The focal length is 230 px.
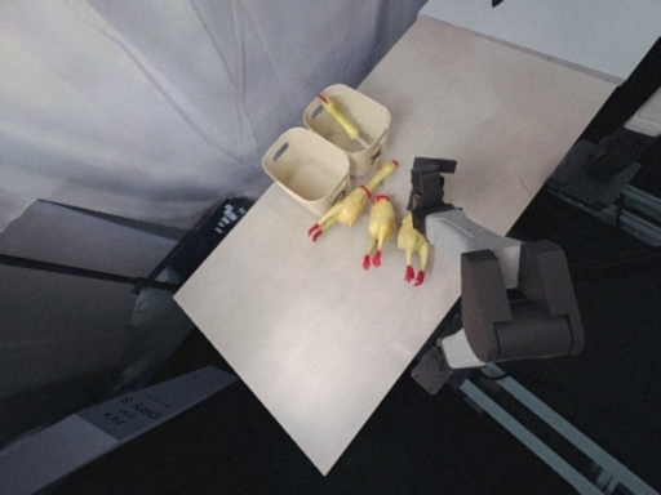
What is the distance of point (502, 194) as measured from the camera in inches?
26.97

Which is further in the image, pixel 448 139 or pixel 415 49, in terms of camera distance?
pixel 415 49

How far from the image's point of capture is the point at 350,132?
0.744 metres

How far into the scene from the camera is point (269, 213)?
81.6 centimetres

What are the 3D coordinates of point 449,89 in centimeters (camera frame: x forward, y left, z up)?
(80.2, -41.1, 54.4)

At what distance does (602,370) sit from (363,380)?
56.7 centimetres

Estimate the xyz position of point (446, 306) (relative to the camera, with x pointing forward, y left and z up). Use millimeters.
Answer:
(641, -317, -161)

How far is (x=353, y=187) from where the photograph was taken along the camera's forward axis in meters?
0.780

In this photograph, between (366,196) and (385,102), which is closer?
(366,196)

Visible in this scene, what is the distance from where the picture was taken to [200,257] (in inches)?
38.02

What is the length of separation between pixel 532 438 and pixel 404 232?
0.552 m

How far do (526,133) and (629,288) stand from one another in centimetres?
49.4

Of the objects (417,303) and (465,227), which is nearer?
(465,227)

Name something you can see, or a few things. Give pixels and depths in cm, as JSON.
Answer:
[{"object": "yellow rubber chicken", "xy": [409, 241], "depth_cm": 61.3}]

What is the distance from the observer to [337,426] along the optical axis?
619 mm

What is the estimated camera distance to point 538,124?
71.5cm

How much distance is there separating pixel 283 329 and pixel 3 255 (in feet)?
2.036

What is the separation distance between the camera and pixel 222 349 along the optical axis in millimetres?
727
